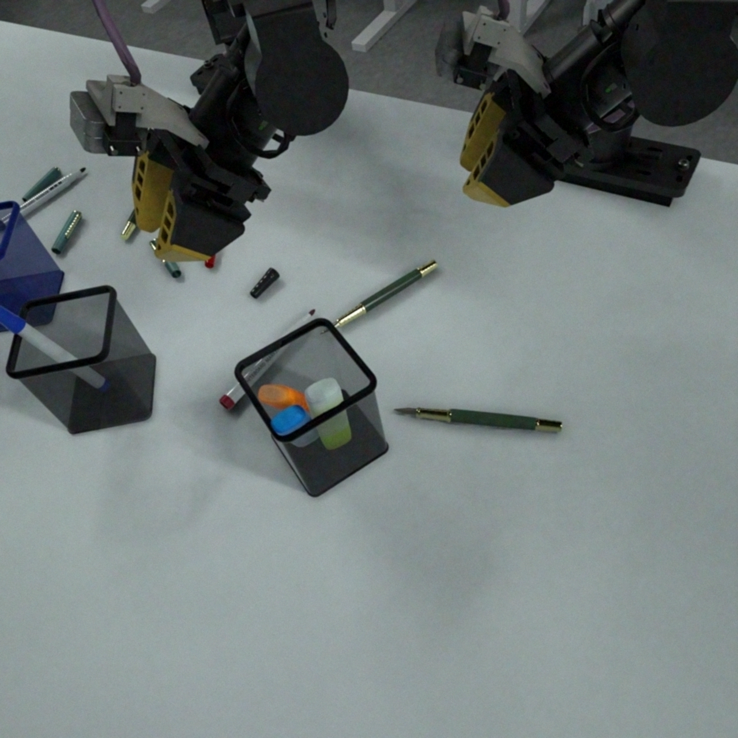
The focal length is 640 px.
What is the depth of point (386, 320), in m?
0.620
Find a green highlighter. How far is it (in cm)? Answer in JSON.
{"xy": [321, 402], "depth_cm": 43.2}
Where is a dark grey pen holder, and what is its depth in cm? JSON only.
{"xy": [105, 364], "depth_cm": 52.0}
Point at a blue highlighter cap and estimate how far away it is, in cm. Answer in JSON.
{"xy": [288, 420], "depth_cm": 42.8}
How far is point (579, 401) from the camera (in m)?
0.540
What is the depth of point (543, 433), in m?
0.527
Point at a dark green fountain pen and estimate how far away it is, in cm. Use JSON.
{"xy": [485, 421], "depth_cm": 53.0}
